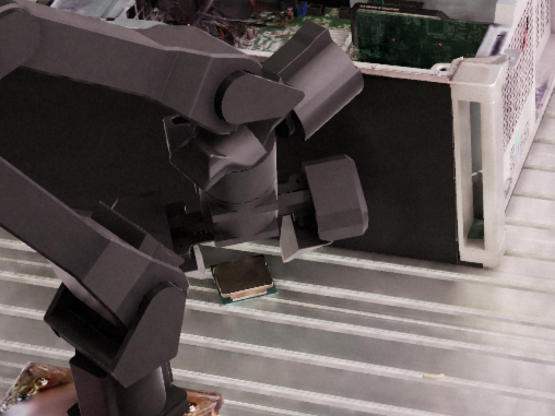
Give me the range from the camera to pixel (524, 157). Answer in a sentence.
Answer: It's 1.47 m away.
How far from the camera would you say pixel (473, 119) is? Tell me briefly.
Answer: 1.33 m, roughly.
What distance is pixel (134, 363) from the camera at? Tell me briefly.
Answer: Around 1.17 m.
If you measured straight from pixel (413, 308) to the cpu seen at (233, 286) with a ruler, what would you get? Answer in a sentence.
Answer: I get 0.14 m.
Camera distance of the cpu seen at (233, 286)? Answer in a sentence.
Answer: I'd say 1.37 m.
depth of pixel (374, 383)
Answer in a sentence.
Answer: Pixel (374, 383) sits about 1.28 m away.
Please report the distance between the lens and pixel (231, 203). Answer in a sentence.
Answer: That's 1.23 m.
Depth of pixel (284, 223) from the viewer? Tell me briefly.
Answer: Roughly 1.34 m.
